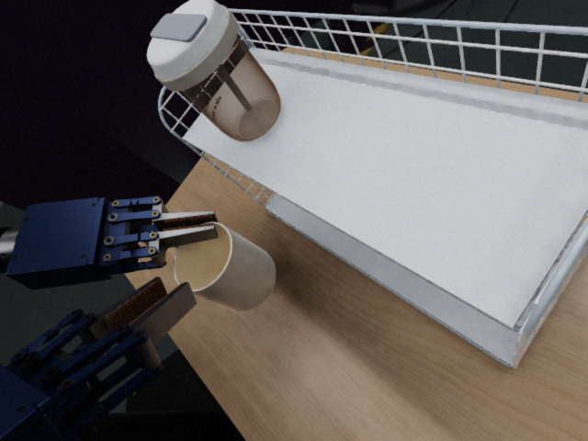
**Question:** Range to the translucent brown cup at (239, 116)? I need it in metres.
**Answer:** 0.312 meters

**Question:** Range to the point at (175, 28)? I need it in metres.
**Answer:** 0.268 meters

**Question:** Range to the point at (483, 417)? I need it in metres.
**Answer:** 0.332 meters

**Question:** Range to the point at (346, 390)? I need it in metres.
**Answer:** 0.402 meters

